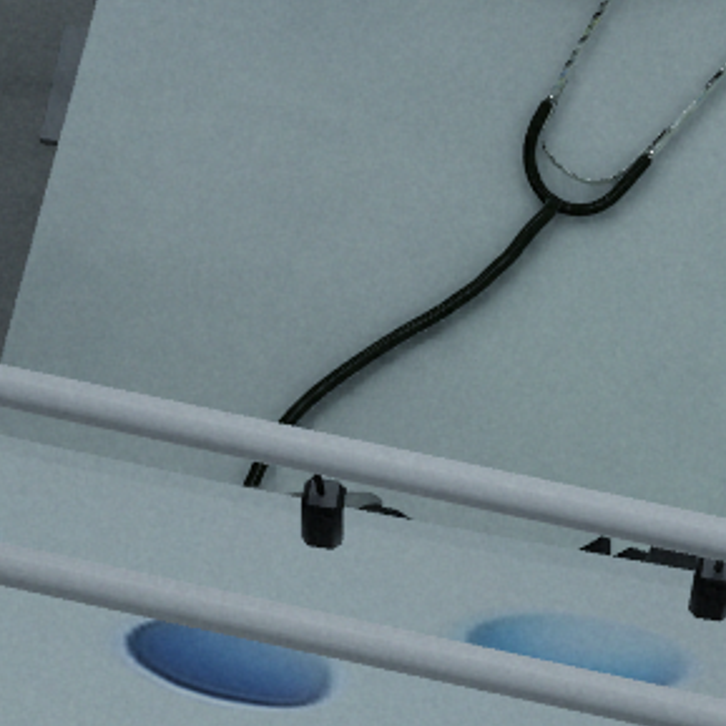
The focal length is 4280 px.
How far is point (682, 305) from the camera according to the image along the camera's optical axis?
227.9 centimetres

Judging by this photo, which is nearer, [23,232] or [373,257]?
[373,257]

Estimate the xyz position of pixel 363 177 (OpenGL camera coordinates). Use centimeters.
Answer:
(0.0, 10.0, -231.3)

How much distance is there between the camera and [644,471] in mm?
2235

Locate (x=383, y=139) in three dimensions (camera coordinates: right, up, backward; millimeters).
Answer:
(11, 121, -2324)

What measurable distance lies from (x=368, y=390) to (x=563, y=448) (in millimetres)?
108

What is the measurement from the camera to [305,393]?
2233 mm

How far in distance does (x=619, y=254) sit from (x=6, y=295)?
91.3 cm

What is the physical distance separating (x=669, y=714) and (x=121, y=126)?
122.1 cm

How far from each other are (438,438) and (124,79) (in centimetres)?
27.6

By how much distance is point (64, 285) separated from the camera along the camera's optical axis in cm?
228.2

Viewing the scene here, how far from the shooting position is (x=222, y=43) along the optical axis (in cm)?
235.0

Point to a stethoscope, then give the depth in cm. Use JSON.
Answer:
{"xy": [546, 116], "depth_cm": 232.3}

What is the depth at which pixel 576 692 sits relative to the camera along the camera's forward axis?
1.147 metres

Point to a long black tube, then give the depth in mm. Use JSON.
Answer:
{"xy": [450, 307], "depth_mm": 2260}

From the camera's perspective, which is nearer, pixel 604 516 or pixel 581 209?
pixel 604 516

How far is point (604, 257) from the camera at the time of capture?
90.23 inches

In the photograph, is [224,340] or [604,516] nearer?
[604,516]

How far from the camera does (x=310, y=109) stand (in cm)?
233.2
